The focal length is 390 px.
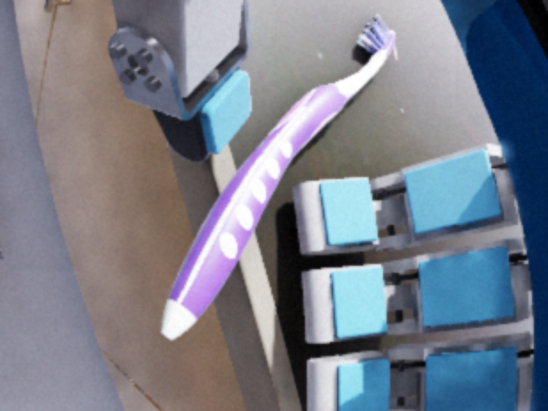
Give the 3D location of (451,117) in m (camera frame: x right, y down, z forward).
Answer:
(0.124, -0.060, 0.247)

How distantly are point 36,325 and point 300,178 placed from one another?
92.3cm

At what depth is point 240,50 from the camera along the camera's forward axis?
0.355 ft

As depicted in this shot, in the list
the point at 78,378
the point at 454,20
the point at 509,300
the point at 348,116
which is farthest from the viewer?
the point at 78,378

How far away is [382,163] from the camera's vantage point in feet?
0.618

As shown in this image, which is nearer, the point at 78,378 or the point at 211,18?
the point at 211,18

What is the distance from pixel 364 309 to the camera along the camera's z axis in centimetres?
12.3

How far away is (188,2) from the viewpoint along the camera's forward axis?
69 mm

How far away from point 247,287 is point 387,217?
57 millimetres

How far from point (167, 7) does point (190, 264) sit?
0.230 ft

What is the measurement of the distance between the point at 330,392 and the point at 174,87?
0.101 metres

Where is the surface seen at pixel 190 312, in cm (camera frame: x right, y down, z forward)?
(-2.3, 3.0, 10.5)

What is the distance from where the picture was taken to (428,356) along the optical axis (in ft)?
0.382

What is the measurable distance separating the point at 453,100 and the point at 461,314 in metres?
0.191

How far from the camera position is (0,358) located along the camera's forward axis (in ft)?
2.384

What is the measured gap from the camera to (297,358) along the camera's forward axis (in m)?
0.142

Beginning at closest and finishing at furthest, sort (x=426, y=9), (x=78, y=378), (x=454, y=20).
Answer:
1. (x=454, y=20)
2. (x=426, y=9)
3. (x=78, y=378)

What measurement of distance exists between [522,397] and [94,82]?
0.384 meters

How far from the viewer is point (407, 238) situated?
0.135m

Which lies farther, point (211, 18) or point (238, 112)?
point (238, 112)

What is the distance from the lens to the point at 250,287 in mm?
134

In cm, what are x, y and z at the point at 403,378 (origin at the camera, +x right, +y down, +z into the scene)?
(4.8, 6.0, 12.4)

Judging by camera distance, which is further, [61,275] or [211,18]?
[61,275]
